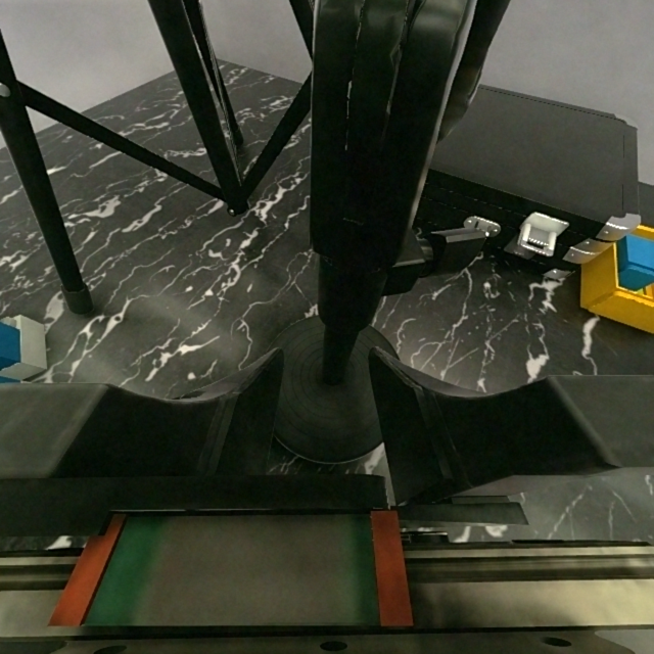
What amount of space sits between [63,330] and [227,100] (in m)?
0.30

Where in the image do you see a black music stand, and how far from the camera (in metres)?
[12, 92], 0.122 metres

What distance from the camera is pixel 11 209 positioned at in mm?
286

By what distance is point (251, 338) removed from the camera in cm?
21.4

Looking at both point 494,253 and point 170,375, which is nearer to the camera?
point 170,375

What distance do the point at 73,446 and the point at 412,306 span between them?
0.23m

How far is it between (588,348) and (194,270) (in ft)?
1.24

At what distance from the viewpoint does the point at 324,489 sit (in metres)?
0.03

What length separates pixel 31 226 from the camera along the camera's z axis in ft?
0.90

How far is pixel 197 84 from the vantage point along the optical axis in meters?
0.16

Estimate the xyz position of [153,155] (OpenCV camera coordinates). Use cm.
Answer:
(-13.4, -13.2, 18.5)

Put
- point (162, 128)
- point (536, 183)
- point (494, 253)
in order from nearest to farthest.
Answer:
point (536, 183) < point (494, 253) < point (162, 128)

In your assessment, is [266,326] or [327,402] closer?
[327,402]

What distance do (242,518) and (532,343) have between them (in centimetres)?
27.0

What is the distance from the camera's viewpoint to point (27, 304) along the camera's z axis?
0.23 m

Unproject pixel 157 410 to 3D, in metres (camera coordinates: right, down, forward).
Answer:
(-0.032, 0.016, 0.045)

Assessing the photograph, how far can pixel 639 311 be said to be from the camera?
8.10 inches

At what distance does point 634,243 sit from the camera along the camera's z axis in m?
0.22
